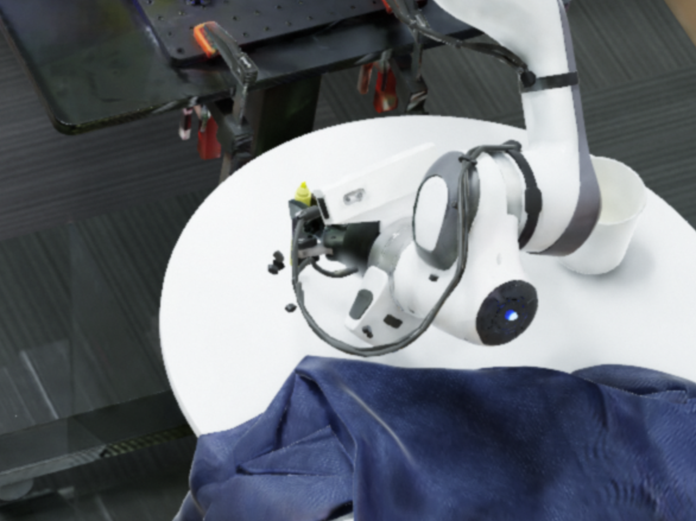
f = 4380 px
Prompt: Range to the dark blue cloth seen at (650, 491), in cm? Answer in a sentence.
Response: Its depth is about 425 centimeters.

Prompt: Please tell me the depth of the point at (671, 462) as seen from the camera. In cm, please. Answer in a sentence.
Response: The point at (671, 462) sits about 429 centimeters away.

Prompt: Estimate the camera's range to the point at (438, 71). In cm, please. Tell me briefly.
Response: Depth: 569 centimeters.

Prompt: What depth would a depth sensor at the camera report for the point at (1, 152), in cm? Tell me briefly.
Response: Looks like 550 centimeters.

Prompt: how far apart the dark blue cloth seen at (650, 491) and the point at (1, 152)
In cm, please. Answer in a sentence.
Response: It's about 150 centimeters.

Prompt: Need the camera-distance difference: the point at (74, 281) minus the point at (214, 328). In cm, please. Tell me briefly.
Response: 100 centimeters farther.

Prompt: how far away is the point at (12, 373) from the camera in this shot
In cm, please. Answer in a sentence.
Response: I'd say 526 centimeters.

